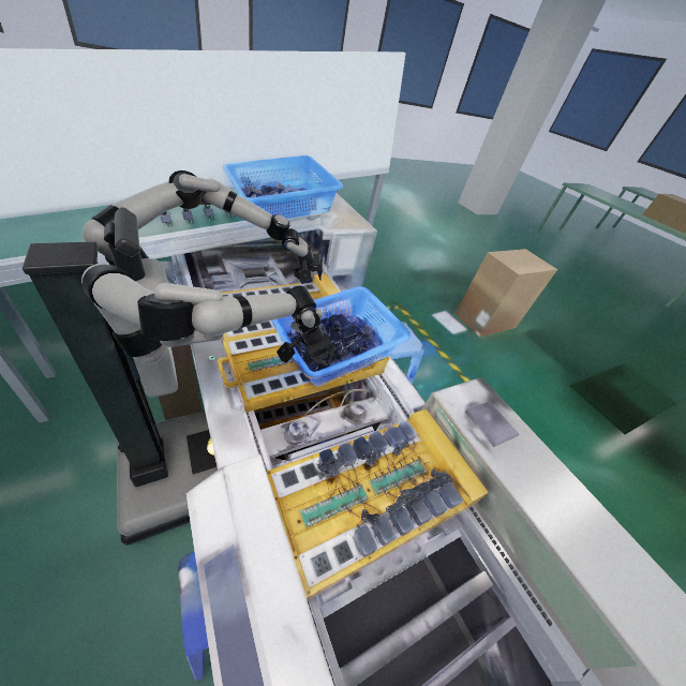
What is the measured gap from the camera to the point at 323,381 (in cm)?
111.6

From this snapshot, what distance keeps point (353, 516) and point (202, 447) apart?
0.95m

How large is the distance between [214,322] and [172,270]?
1371mm

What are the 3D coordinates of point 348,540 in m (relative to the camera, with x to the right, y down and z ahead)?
(0.015, 0.489, 0.805)

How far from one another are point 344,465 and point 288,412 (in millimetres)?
684

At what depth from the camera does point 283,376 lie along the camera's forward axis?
114.3 cm

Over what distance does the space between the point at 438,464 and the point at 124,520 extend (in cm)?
121.5

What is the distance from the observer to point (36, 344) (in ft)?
5.64

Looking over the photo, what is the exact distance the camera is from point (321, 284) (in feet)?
5.08

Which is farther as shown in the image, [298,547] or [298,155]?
[298,155]

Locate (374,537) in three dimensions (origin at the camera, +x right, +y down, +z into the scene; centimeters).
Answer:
(8.0, 49.1, 82.1)

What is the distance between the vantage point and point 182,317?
1.845 feet

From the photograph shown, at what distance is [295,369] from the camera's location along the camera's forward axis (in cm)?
119.3

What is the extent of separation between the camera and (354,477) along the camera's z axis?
0.94m

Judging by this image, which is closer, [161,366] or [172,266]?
[161,366]

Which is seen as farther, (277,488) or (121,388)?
(121,388)

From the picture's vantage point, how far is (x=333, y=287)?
1.54 meters
